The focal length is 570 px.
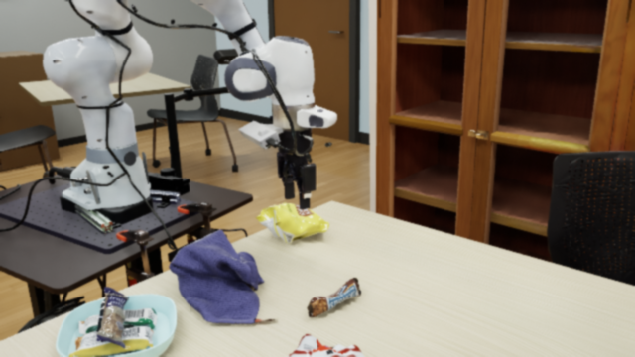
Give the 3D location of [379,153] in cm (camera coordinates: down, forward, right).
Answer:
(-10.3, 230.9, 25.3)

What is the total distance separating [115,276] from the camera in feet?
8.83

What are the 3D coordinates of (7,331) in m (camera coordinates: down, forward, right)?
(0.611, 2.260, -1.237)

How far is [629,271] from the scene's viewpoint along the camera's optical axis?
1513 millimetres

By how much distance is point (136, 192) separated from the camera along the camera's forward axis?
1356 millimetres

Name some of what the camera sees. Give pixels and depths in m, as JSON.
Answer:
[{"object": "snack bar", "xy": [110, 309], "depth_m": 0.920}, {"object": "yellow snack bag", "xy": [279, 225], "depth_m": 1.250}, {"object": "brown snack packet", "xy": [342, 294], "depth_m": 1.028}, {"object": "purple-blue cloth", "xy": [206, 288], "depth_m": 1.047}]

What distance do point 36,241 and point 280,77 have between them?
26.50 inches

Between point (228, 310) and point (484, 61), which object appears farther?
point (484, 61)

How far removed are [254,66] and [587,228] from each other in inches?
38.74

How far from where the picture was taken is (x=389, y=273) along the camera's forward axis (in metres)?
1.16

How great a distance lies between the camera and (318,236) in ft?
4.38

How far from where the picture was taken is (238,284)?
1077 millimetres

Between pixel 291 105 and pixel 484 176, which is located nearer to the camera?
pixel 291 105

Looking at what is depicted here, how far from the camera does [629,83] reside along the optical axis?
1.62 metres

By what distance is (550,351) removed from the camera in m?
0.90

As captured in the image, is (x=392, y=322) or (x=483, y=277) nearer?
(x=392, y=322)

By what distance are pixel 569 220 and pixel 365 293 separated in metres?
0.68

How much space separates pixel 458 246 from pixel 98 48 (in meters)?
0.91
